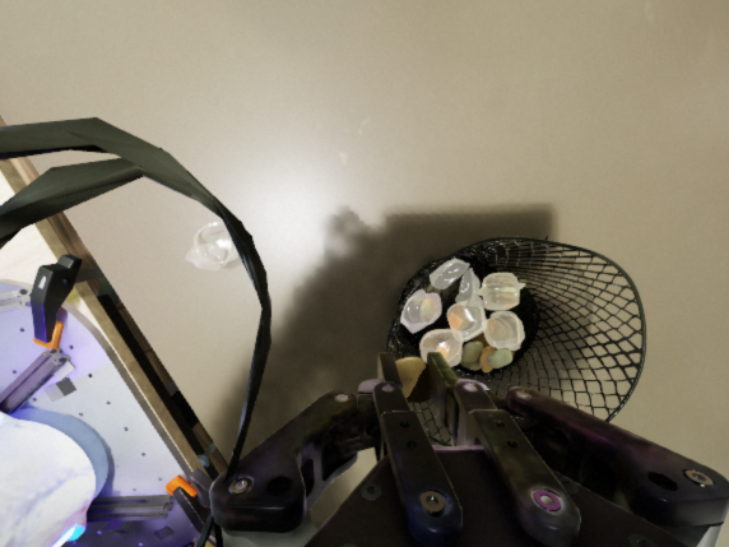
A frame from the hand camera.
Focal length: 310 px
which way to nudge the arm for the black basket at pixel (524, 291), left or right Right
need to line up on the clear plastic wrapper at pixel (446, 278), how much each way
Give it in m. Right by 0.065 m; up by 0.025 m
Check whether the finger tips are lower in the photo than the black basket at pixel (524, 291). Yep
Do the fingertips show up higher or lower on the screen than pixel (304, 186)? Lower
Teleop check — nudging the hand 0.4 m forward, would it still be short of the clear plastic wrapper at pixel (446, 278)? Nope
